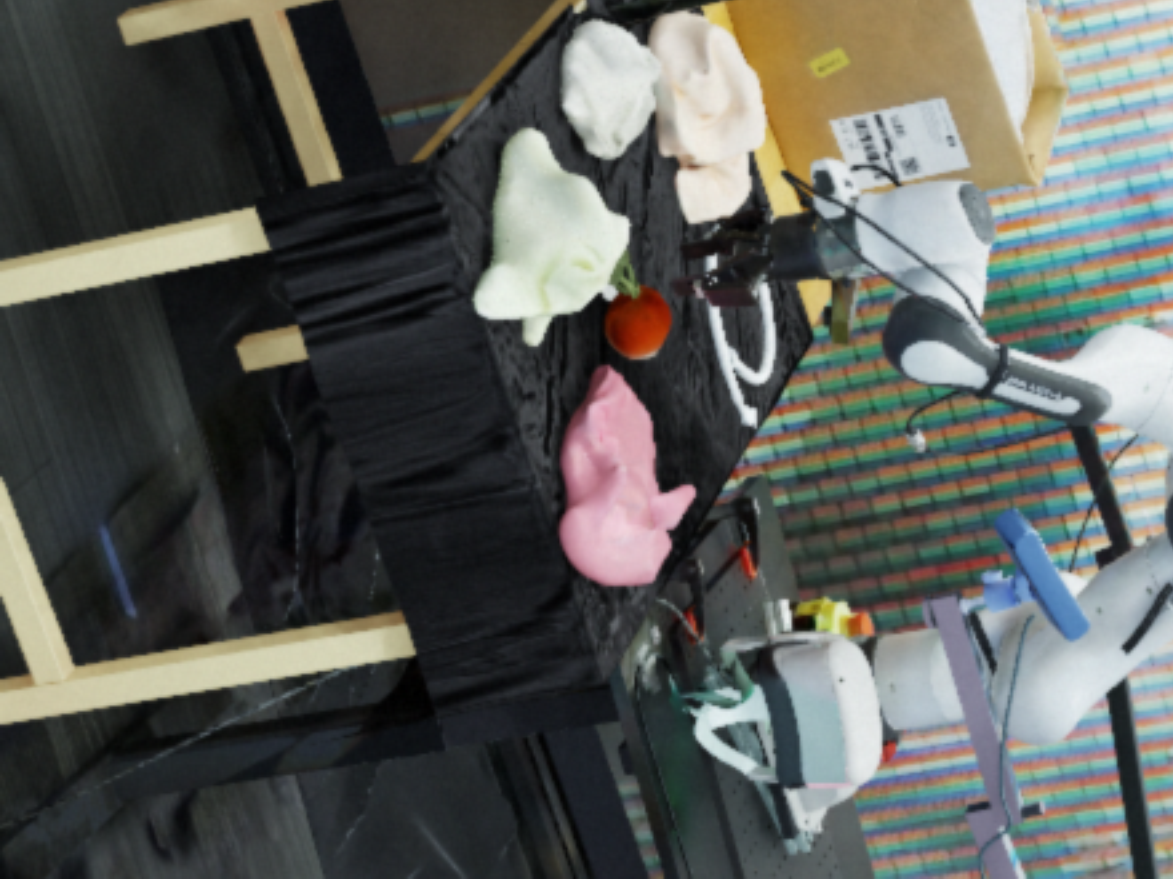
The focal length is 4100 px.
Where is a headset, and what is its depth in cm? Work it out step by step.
Location: (843, 733)
Edge pixels: (687, 712), (879, 712)
Size in pixels = 879 − 687 = 192 px
True size ≈ 22.8 cm
Depth = focal length × true size / size in pixels = 4100 × 22.8 / 192 = 486.9 cm
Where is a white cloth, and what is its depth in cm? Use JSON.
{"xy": [611, 78], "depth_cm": 455.9}
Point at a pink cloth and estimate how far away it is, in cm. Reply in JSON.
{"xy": [606, 507], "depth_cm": 432.3}
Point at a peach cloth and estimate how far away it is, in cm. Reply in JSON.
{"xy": [715, 97], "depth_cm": 482.1}
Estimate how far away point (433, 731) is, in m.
4.927
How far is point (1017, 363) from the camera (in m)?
4.365
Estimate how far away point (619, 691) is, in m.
4.543
